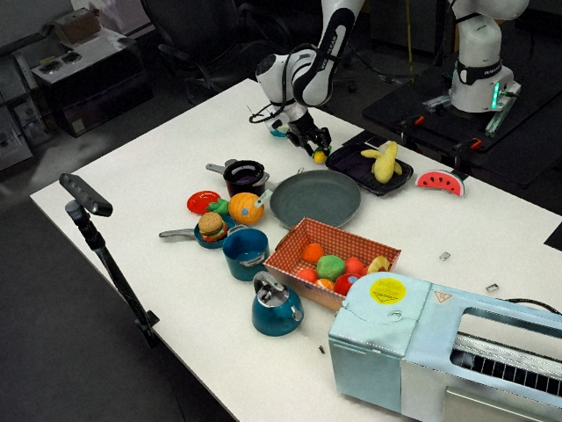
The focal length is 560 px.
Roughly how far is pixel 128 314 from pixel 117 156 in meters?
0.792

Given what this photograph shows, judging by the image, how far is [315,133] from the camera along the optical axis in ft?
5.308

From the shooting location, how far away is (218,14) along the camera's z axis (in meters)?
2.968

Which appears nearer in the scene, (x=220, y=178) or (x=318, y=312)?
(x=318, y=312)

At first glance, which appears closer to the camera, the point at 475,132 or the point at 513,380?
the point at 513,380

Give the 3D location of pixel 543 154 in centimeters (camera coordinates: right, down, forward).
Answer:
(73.0, -15.8, 156.8)

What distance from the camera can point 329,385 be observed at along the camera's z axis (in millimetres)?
1142

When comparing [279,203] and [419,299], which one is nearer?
[419,299]

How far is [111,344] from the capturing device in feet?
7.470

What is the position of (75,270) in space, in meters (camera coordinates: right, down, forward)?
(-0.961, 0.278, 2.637)

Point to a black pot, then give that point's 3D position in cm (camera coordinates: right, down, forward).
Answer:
(260, 182), at (-5.7, -7.9, 155.4)

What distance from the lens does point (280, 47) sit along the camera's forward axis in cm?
294.3

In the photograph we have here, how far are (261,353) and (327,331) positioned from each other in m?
0.152

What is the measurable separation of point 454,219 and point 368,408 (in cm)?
57.9

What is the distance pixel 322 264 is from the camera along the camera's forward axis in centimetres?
130.2

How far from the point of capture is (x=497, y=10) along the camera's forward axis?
143.1 centimetres

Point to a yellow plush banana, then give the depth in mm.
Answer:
(384,155), 1584 mm

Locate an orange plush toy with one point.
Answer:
[242, 201]

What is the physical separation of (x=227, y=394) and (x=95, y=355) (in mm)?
1272

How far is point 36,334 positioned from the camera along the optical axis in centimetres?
237.2
